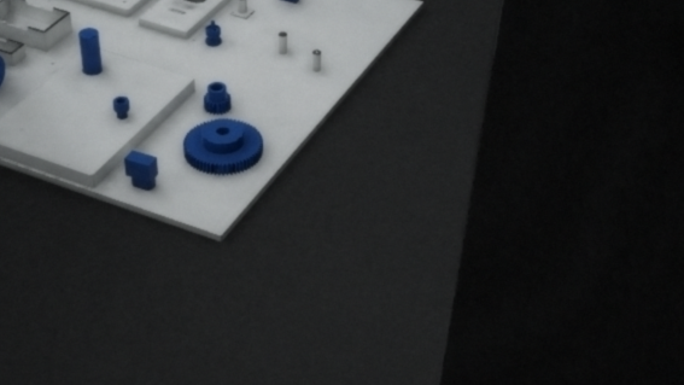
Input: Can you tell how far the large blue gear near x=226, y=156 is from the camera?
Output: 997 mm
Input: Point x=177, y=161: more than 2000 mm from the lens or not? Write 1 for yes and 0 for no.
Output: 0
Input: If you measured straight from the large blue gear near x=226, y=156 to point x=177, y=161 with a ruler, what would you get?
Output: 40 mm
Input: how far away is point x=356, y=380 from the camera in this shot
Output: 839 mm
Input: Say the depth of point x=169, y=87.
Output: 1061 mm
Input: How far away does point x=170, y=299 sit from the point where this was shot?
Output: 894 mm
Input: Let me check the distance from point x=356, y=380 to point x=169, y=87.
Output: 342 mm
